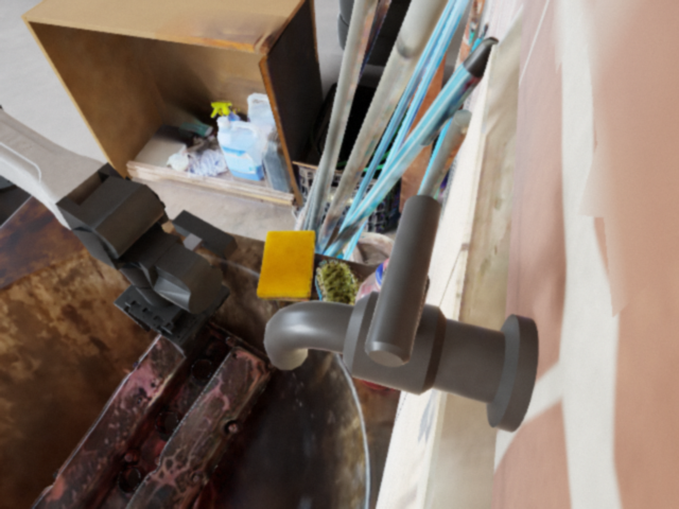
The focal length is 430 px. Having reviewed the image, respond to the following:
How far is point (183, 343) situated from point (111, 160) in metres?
1.66

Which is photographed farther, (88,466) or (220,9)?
(220,9)

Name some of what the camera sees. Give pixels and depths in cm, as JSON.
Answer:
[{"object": "white jug", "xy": [238, 134], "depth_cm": 171.9}, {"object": "yellow sponge", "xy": [289, 263], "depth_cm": 60.7}, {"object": "dark tap", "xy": [482, 363], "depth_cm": 11.9}]

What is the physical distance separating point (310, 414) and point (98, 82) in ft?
5.66

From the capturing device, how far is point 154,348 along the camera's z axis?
62.7cm

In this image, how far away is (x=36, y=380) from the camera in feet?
2.23

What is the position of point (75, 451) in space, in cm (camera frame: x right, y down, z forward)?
(-35.9, 26.8, 58.1)

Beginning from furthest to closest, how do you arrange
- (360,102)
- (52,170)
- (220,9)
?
(360,102) → (220,9) → (52,170)

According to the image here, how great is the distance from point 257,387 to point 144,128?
183.5 cm

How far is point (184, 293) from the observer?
1.484ft

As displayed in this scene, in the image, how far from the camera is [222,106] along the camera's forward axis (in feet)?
5.96

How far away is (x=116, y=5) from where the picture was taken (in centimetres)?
141.3

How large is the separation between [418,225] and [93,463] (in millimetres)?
650

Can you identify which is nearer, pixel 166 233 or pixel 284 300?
pixel 166 233

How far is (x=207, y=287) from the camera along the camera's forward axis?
1.559 feet

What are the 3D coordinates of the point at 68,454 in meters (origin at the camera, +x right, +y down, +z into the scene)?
(-0.445, 0.328, 0.700)

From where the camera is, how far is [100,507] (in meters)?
0.60

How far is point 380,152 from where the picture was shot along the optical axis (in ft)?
3.49
